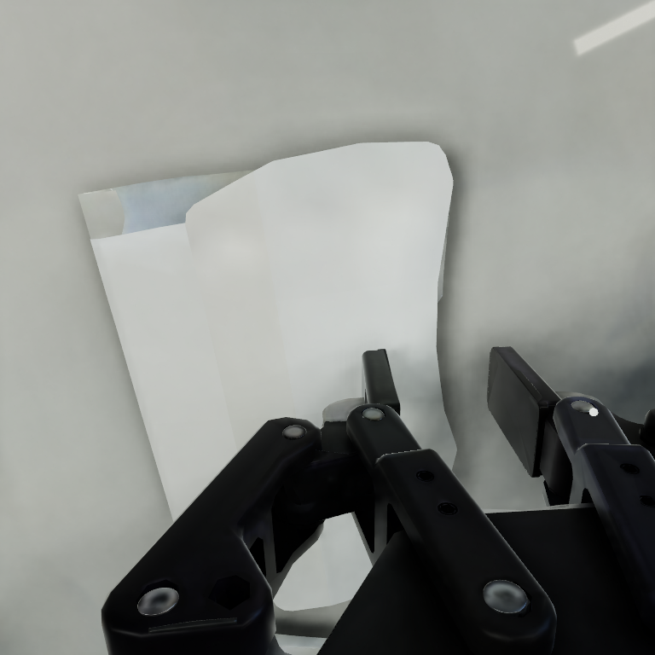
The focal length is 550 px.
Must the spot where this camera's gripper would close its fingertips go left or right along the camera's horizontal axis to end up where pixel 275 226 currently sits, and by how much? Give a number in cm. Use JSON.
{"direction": "left", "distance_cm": 4.8}

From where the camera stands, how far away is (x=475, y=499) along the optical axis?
0.697 ft

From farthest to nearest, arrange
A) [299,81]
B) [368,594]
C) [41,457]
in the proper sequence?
[41,457], [299,81], [368,594]

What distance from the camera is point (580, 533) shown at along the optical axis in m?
0.091

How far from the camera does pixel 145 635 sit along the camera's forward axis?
7.2 cm

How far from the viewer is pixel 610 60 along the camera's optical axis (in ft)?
0.520

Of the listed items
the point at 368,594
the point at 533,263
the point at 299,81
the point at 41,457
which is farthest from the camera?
the point at 41,457

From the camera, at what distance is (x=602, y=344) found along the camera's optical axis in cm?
19.0

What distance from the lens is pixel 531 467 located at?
5.49 inches

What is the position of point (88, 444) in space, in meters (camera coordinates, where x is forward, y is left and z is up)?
(0.201, 0.088, -0.043)

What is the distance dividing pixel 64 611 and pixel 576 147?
263mm

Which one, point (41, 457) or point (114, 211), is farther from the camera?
point (41, 457)

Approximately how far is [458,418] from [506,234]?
0.068 m

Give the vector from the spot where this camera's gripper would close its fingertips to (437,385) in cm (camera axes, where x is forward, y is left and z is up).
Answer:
(1.0, -0.3, -0.4)

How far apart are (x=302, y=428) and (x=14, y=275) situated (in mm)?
120

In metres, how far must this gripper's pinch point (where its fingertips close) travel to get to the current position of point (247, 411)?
0.062

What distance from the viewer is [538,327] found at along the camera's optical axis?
0.615 feet

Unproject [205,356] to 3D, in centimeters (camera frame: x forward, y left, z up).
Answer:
(17.8, 3.9, -0.9)

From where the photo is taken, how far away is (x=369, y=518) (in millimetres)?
124

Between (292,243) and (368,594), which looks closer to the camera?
(368,594)

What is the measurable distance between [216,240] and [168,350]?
41 millimetres

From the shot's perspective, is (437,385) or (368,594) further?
(437,385)

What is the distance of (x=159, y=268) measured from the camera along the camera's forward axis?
169mm

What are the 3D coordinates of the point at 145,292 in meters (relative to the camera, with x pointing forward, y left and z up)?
(0.172, 0.057, 0.011)

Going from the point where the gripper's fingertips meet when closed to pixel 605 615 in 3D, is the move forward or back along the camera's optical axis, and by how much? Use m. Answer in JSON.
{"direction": "back", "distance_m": 0.096}

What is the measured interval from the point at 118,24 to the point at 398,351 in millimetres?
126

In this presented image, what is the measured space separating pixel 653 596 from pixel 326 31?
0.151 m
